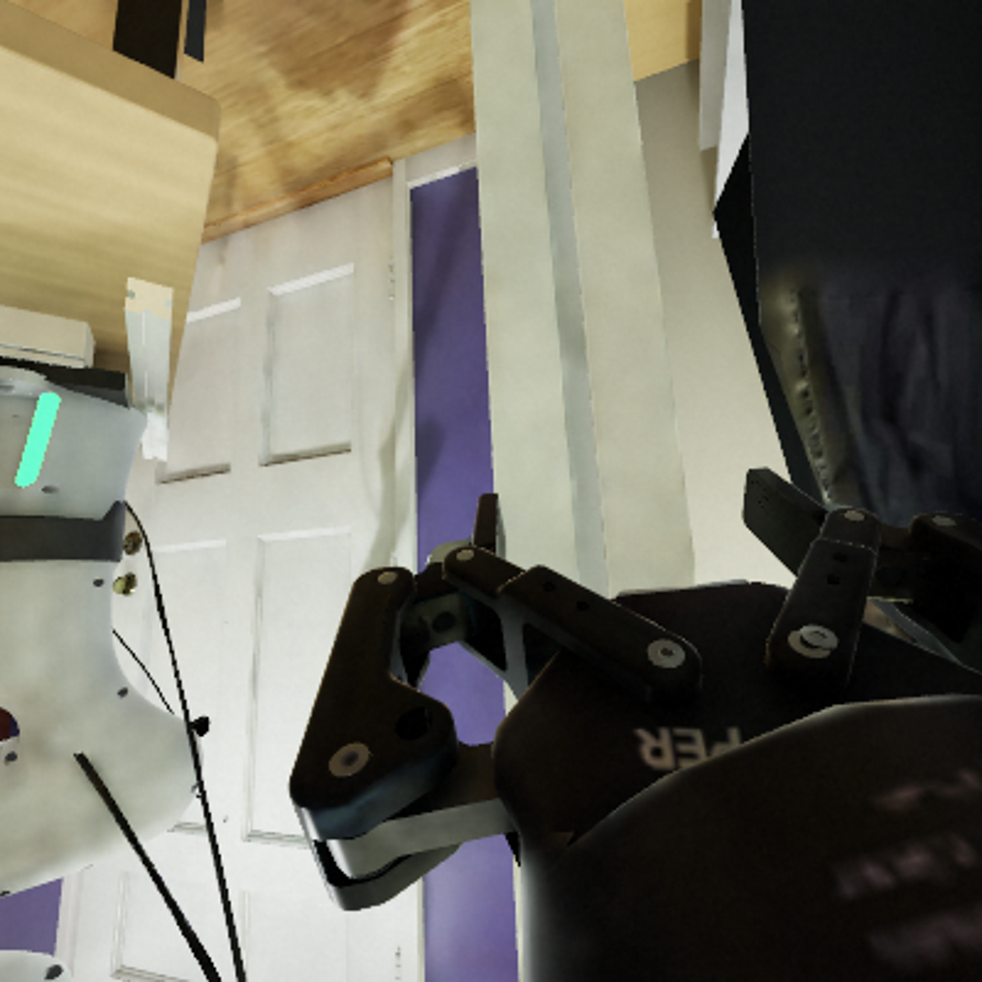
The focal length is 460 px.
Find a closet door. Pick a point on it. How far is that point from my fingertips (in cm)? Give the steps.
Where the fingertips would meet: pixel (617, 491), depth ≈ 17.4 cm
Closet door: pixel (622, 263), depth ≈ 20.9 cm
Ahead = object depth − fingertip depth = 20.9 − 17.4 = 3.5 cm
Right of the fingertips ≈ 0.9 cm
Down from the fingertips ≈ -10.4 cm
Total distance = √(ahead² + right² + down²) = √(3.5² + 0.9² + (-10.4)²) = 11.0 cm
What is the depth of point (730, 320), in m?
0.882
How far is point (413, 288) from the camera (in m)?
1.125
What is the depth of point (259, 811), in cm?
104.2
